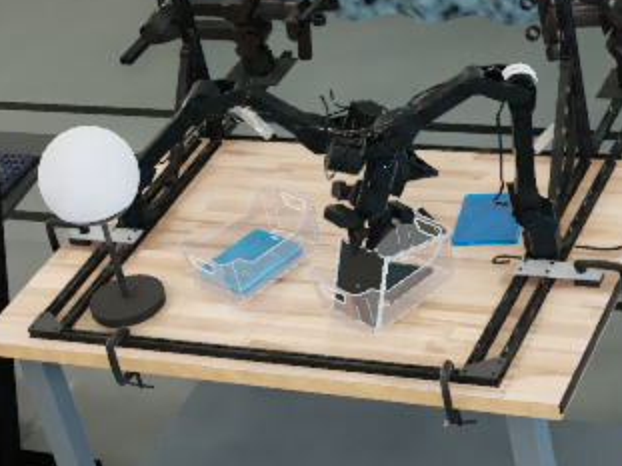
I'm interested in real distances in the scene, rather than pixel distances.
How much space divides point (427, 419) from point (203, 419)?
0.534 meters

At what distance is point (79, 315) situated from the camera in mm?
3899

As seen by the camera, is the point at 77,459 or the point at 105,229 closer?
the point at 105,229

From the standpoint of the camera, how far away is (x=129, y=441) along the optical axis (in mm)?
4779

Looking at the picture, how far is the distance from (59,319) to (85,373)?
1.164 m

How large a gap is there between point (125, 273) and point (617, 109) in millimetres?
1099

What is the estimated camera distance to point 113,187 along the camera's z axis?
3.663m

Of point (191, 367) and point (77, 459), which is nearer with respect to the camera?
point (191, 367)

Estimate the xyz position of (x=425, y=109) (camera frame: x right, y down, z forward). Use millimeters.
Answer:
(207, -225, 3511)

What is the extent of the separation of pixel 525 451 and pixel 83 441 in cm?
104.2

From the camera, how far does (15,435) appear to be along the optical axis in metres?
4.681

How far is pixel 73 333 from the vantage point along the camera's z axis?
3.826 metres

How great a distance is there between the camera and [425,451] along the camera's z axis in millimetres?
4195

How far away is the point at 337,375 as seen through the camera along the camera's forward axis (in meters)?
3.565

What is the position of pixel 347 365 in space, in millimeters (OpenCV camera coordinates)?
(66, 243, 3554)

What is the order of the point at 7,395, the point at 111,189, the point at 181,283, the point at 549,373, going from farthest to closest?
the point at 7,395
the point at 181,283
the point at 111,189
the point at 549,373

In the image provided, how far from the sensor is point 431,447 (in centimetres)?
420.2

